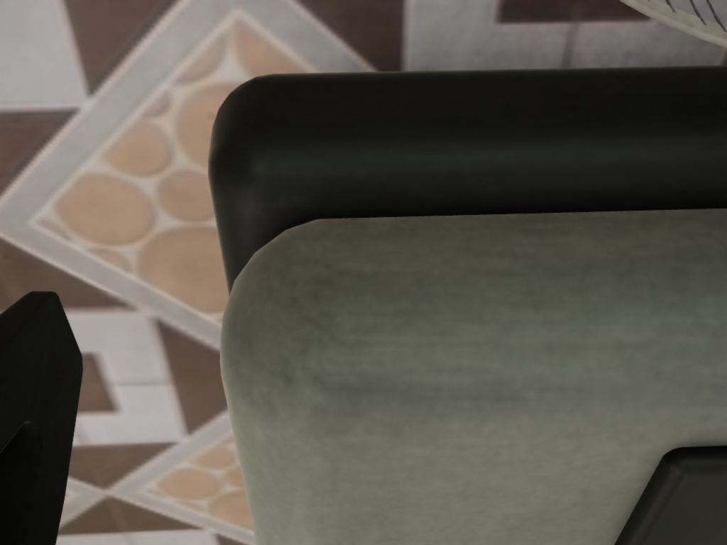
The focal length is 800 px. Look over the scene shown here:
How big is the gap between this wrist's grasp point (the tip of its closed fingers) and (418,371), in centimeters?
13.3

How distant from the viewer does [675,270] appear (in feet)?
0.792

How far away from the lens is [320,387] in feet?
0.750

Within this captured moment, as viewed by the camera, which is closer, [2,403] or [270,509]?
[2,403]

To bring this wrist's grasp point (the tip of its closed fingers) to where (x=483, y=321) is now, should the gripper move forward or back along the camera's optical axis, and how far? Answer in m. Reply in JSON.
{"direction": "forward", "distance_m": 0.133}

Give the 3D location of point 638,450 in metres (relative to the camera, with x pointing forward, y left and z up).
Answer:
(0.243, -0.084, -0.054)

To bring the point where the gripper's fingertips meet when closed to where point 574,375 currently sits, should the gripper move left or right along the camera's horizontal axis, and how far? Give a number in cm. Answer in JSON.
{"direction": "right", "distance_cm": 5.2}

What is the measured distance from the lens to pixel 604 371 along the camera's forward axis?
23.1cm

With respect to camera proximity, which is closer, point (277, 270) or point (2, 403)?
point (2, 403)

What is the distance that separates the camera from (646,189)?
0.282m

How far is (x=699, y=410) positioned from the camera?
23.6 cm

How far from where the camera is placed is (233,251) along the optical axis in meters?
0.303

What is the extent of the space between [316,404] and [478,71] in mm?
149

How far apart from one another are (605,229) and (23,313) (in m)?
0.204

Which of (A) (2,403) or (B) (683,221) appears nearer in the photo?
(A) (2,403)

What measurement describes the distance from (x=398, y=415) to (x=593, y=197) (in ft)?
0.364

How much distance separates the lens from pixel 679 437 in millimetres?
241

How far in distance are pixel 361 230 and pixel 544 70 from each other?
0.107m

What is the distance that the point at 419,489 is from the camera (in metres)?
0.254

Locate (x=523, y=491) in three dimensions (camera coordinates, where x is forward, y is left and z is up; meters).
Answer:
(0.259, -0.052, -0.071)

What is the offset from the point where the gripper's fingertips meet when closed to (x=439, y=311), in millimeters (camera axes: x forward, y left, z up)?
(134, -13, -5)

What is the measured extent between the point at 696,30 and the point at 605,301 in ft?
0.365

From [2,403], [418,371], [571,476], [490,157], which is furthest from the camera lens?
[490,157]

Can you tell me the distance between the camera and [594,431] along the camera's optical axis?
237mm

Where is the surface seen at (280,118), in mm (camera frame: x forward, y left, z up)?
(280, 29, 54)

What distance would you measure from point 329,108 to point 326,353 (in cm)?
9.9

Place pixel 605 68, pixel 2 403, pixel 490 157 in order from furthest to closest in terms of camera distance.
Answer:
pixel 605 68 > pixel 490 157 > pixel 2 403
